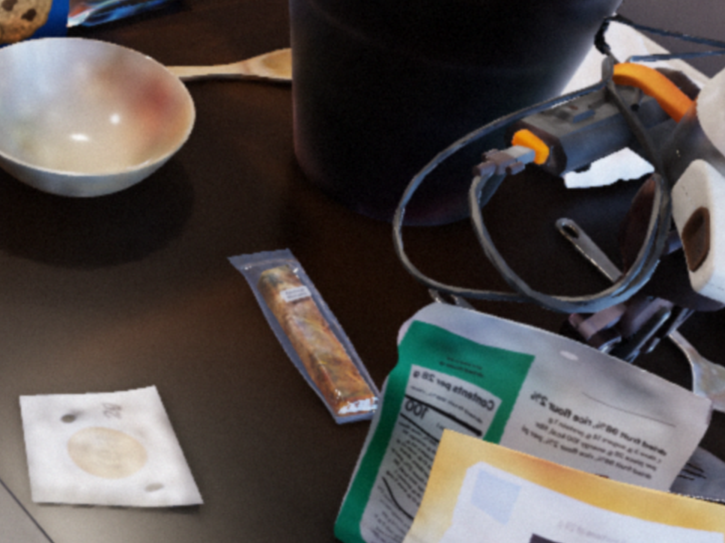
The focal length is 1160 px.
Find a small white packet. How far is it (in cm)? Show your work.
Location: (74, 436)
Opposite edges: (27, 456), (180, 445)
Size in pixels = √((180 - 27)² + (456 - 445)²) = 153 px
True size ≈ 8.8 cm
Distance = focal length · true size / size in pixels = 1160 · 8.8 / 153 = 66.7 cm
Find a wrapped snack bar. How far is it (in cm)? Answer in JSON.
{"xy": [304, 321], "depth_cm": 75.9}
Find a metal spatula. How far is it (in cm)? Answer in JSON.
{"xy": [719, 488], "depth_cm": 70.2}
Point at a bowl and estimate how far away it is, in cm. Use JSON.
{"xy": [83, 137], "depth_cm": 88.5}
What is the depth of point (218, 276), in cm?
80.8
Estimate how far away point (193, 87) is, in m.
0.971
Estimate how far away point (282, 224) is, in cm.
86.0
